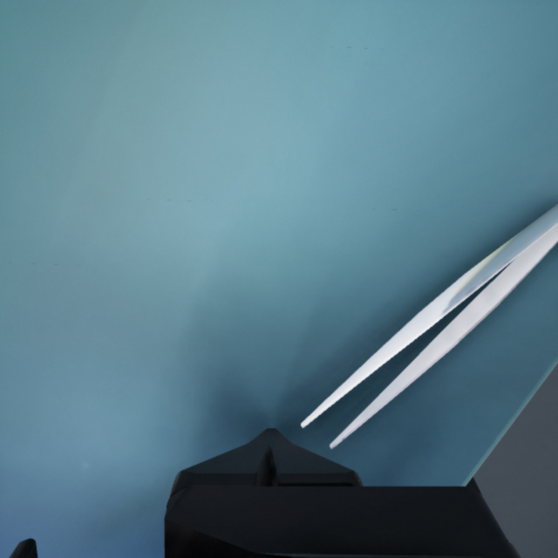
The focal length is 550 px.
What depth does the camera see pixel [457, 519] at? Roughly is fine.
11 centimeters.
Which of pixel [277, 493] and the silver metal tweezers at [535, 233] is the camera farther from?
The silver metal tweezers at [535, 233].
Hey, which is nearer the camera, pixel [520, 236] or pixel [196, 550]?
Pixel [196, 550].
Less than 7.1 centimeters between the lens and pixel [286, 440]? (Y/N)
N.
